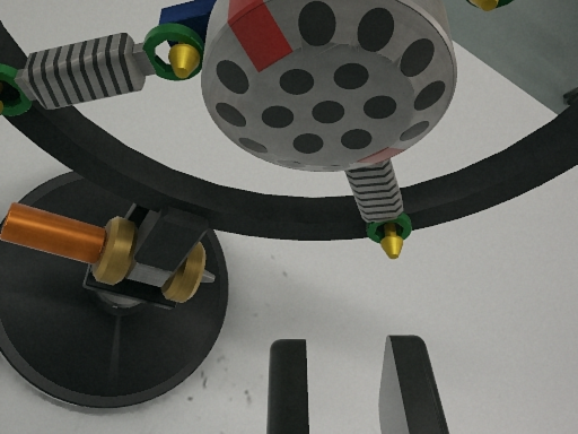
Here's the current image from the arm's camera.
Measured sideways from the fingers, the position of the spring located at [84, 63] is 2.7 inches left.
Along the tool axis, the spring located at [84, 63] sits beyond the tool tip by 3.5 inches.
Of point [27, 15] and the ring located at [90, 150], the manipulator's fingertips sit nearer to the ring located at [90, 150].
The gap between the jaw tips and point [289, 112] is about 2.6 inches.
Moving straight along its axis, the tool tip reaches the level of point [546, 347] after 11.1 inches.
